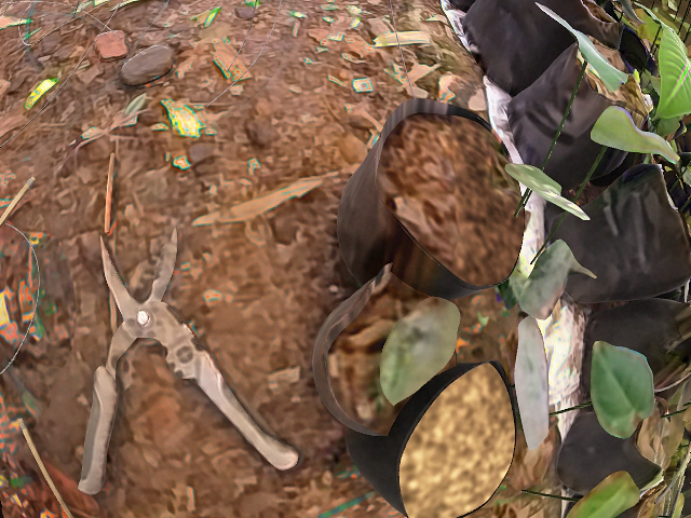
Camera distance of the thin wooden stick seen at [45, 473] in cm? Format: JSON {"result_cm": 14.1}
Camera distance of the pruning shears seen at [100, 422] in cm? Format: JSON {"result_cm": 16.3}
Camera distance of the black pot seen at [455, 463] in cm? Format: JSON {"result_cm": 16.2}
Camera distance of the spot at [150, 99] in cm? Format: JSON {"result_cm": 23.4}
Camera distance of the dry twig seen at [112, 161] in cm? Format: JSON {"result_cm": 21.2}
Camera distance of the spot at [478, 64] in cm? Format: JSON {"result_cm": 33.6}
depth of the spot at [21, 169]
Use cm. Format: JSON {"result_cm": 18.6}
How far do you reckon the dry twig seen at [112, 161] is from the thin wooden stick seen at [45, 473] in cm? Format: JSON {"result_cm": 24.5}
